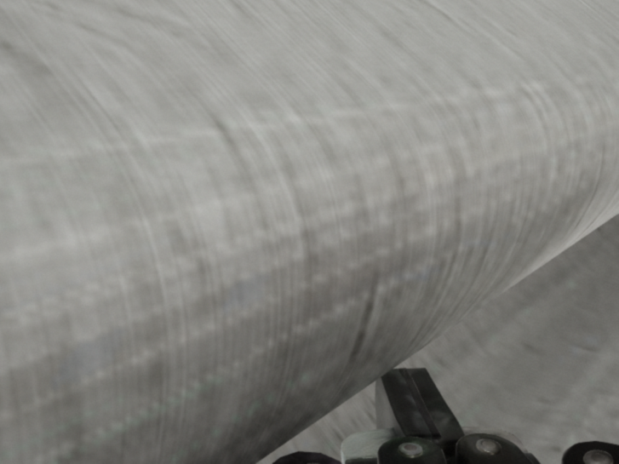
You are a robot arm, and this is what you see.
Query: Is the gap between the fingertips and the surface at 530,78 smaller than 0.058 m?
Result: no
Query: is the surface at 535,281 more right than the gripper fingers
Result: yes
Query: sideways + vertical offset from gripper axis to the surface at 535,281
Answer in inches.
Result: 6.9 in to the right, then 2.7 in down
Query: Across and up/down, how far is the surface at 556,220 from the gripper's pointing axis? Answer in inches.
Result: 1.6 in to the right, then 1.8 in up
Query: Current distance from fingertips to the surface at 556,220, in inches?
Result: 2.5 in
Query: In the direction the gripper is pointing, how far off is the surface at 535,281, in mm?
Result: 346 mm
